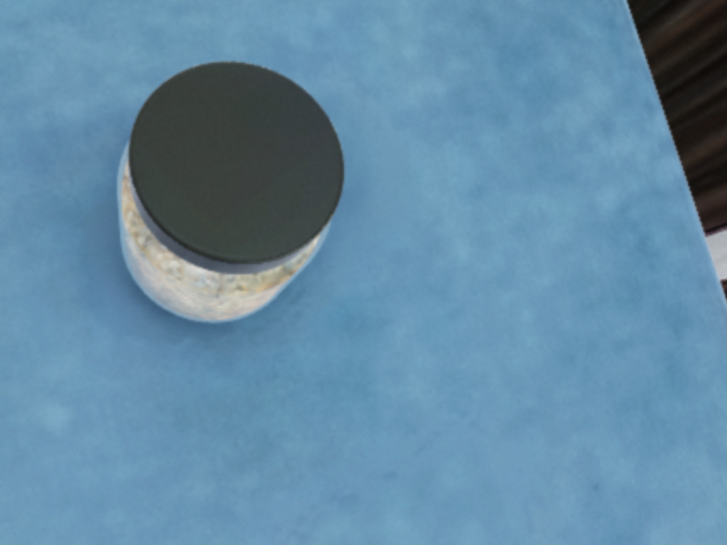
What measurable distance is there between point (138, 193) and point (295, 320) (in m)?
0.12

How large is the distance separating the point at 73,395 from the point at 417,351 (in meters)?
0.15

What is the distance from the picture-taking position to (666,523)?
13.71 inches

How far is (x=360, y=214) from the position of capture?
0.34 m

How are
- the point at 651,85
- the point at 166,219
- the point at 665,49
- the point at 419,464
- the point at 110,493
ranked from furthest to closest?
the point at 665,49 → the point at 651,85 → the point at 419,464 → the point at 110,493 → the point at 166,219

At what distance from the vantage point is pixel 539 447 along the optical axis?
1.107 feet

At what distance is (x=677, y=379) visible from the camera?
1.210 ft

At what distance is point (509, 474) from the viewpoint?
1.082 ft

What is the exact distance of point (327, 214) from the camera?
226mm

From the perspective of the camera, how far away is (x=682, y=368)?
0.37 meters

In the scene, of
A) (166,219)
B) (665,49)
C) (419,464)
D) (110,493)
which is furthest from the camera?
(665,49)

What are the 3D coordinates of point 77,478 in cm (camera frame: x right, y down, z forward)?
(-11.0, 7.9, 27.7)

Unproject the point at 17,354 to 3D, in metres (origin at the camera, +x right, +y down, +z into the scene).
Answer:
(-0.134, 0.032, 0.281)

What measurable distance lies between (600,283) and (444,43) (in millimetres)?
147

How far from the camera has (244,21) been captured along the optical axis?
341mm

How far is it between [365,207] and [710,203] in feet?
2.29

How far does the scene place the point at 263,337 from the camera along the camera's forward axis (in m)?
0.31

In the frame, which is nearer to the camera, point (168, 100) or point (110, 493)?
point (168, 100)

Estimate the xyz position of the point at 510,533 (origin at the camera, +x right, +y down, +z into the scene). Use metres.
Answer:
(0.067, 0.119, 0.323)

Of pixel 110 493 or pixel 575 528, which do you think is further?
pixel 575 528

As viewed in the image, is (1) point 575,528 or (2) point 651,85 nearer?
(1) point 575,528

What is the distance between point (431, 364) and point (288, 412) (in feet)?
0.23

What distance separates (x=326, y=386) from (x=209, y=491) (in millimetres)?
65
